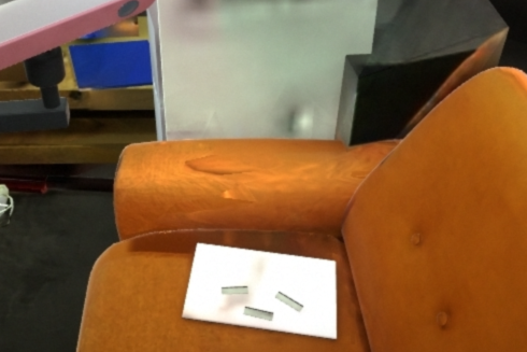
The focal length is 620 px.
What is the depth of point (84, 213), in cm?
206.0
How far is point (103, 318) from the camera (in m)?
1.237
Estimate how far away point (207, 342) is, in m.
1.177
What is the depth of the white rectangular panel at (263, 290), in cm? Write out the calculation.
Physical size ≈ 30.0 cm
Opposite edges: (189, 280), (336, 300)
Size in the image = sqrt((336 - 189)^2 + (300 - 280)^2) = 148 px
Distance from the camera = focal length * physical size / size in the image = 620 * 30.0 / 148 = 125.7 cm
